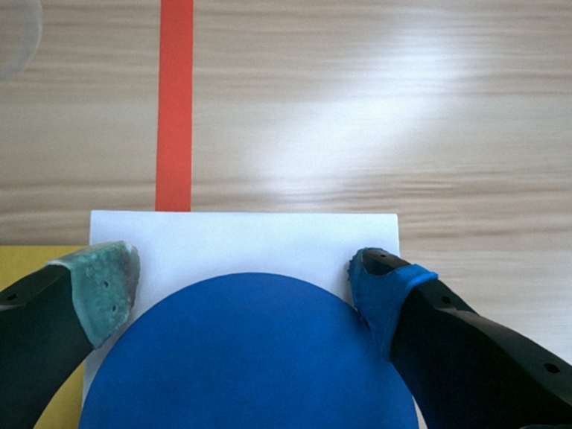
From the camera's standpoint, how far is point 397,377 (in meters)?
0.118

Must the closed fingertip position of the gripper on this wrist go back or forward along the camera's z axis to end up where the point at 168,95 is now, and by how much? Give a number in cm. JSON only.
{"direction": "forward", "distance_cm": 8.9}

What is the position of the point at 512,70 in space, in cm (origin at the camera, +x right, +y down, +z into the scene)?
(14.4, -9.2, 22.4)

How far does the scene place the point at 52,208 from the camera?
0.665 feet

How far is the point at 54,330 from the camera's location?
0.087 meters

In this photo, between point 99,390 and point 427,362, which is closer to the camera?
point 427,362

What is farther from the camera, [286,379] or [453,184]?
[453,184]

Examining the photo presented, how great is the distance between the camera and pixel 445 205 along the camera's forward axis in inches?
8.33

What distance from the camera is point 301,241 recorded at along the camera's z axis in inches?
4.95

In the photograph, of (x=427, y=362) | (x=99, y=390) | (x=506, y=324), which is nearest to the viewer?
(x=427, y=362)

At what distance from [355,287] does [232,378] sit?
0.166 feet

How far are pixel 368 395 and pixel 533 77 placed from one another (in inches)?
8.82

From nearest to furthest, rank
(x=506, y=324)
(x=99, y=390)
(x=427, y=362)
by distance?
(x=427, y=362)
(x=99, y=390)
(x=506, y=324)

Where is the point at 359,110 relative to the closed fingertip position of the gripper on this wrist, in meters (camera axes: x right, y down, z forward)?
(0.059, -0.075, 0.092)

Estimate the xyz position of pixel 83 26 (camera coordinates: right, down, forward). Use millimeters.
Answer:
(-125, -116, 217)

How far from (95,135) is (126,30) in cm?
6.9

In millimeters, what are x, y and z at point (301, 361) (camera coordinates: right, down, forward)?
(5, 49, 118)

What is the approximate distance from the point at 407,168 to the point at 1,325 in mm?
200

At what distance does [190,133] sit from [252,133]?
0.037 meters

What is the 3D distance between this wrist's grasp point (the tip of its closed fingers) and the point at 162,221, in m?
0.031

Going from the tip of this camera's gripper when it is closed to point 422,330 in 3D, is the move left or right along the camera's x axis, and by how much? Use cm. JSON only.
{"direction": "right", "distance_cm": 4.7}

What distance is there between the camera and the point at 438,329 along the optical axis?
0.081m

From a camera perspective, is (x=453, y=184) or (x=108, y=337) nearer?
(x=108, y=337)

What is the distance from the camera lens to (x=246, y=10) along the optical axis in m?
0.223

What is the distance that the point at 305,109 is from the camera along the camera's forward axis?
0.216 m

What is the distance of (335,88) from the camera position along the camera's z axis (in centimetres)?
21.8

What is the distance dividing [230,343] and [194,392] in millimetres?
19
